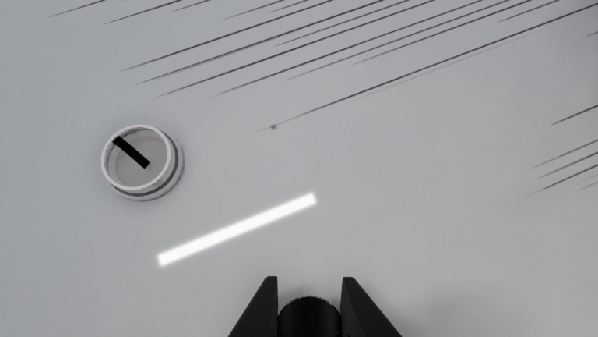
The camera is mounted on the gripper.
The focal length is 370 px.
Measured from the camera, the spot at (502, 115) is 15.2 cm away.
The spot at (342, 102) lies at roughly 15.2 cm from the camera.
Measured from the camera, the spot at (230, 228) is 13.7 cm away.
